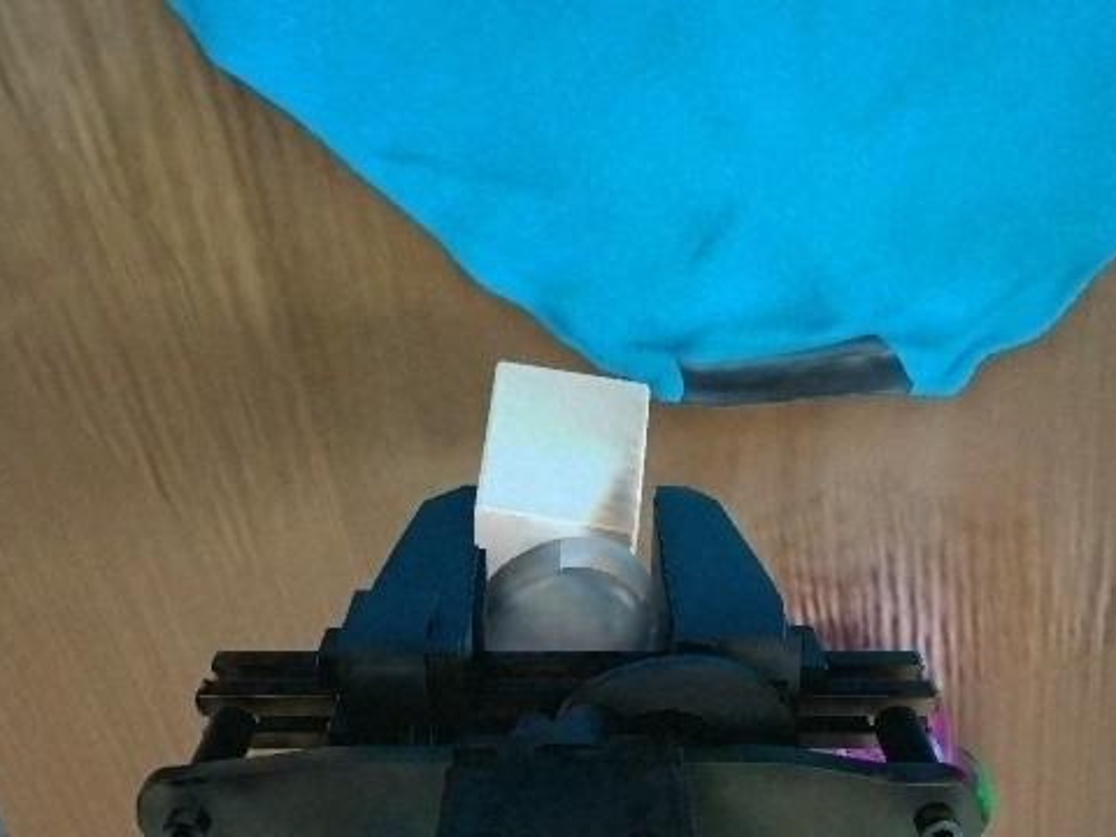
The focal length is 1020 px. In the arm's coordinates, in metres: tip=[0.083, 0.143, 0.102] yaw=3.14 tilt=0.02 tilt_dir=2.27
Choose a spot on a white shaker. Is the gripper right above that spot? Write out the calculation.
White shaker: pixel (566, 424)
Spot straight below the gripper: (567, 453)
Offset right in the image ≈ 0.000 m
Offset up in the image ≈ 0.018 m
Image right, in the arm's axes = (cos(yaw), sin(yaw)) = (cos(3.14), sin(3.14)) = (-1.000, 0.002)
Image up, in the arm's axes = (-sin(yaw), cos(yaw)) = (-0.002, -1.000)
Move = offset right * image right + offset up * image up = 0.000 * (-1.000, 0.002) + 0.018 * (-0.002, -1.000) = (0.000, -0.018) m
Goal = tip + move = (0.083, 0.143) + (0.000, -0.018) = (0.083, 0.125) m
Length of the move = sqrt(0.000^2 + (-0.018)^2) = 0.018 m
Lined up (within 0.02 m)? 0.018 < 0.02, so yes
